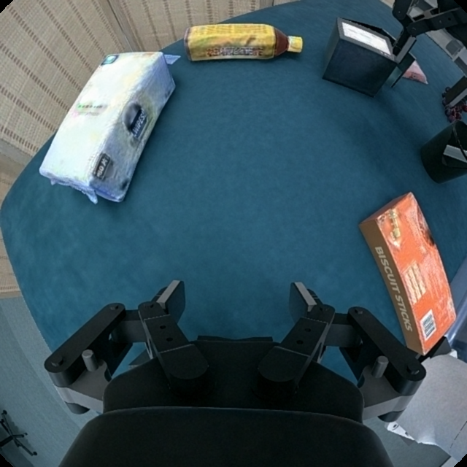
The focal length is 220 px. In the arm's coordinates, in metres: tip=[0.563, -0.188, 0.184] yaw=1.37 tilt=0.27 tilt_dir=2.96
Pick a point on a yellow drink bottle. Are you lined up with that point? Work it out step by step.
Yellow drink bottle: pixel (216, 36)
Going straight down, the gripper lands at: (238, 278)
Error right in the picture ≈ -0.036 m
Error up in the picture ≈ 0.367 m
Picture right, in the arm's axes = (cos(yaw), sin(yaw)) = (cos(1.37), sin(1.37)) = (0.199, 0.980)
Picture up, in the arm's axes = (-sin(yaw), cos(yaw)) = (-0.980, 0.199)
Move = error right * picture right + error up * picture up = -0.036 * (0.199, 0.980) + 0.367 * (-0.980, 0.199) = (-0.367, 0.038) m
Goal = tip + move = (0.563, -0.188) + (-0.367, 0.038) = (0.196, -0.150) m
Length of the move = sqrt((-0.367)^2 + 0.038^2) = 0.369 m
Lined up (within 0.02 m)? 0.369 >= 0.02, so no
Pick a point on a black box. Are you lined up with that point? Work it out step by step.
Black box: pixel (354, 43)
Going straight down, the gripper lands at: (238, 278)
Error right in the picture ≈ 0.170 m
Error up in the picture ≈ 0.325 m
Picture right, in the arm's axes = (cos(yaw), sin(yaw)) = (cos(1.37), sin(1.37)) = (0.199, 0.980)
Picture up, in the arm's axes = (-sin(yaw), cos(yaw)) = (-0.980, 0.199)
Move = error right * picture right + error up * picture up = 0.170 * (0.199, 0.980) + 0.325 * (-0.980, 0.199) = (-0.285, 0.231) m
Goal = tip + move = (0.563, -0.188) + (-0.285, 0.231) = (0.278, 0.043) m
Length of the move = sqrt((-0.285)^2 + 0.231^2) = 0.367 m
Lined up (within 0.02 m)? 0.367 >= 0.02, so no
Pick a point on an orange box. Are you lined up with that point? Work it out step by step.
Orange box: pixel (398, 224)
Going straight down, the gripper lands at: (238, 278)
Error right in the picture ≈ 0.202 m
Error up in the picture ≈ 0.064 m
Picture right, in the arm's axes = (cos(yaw), sin(yaw)) = (cos(1.37), sin(1.37)) = (0.199, 0.980)
Picture up, in the arm's axes = (-sin(yaw), cos(yaw)) = (-0.980, 0.199)
Move = error right * picture right + error up * picture up = 0.202 * (0.199, 0.980) + 0.064 * (-0.980, 0.199) = (-0.023, 0.211) m
Goal = tip + move = (0.563, -0.188) + (-0.023, 0.211) = (0.540, 0.023) m
Length of the move = sqrt((-0.023)^2 + 0.211^2) = 0.212 m
Lined up (within 0.02 m)? 0.212 >= 0.02, so no
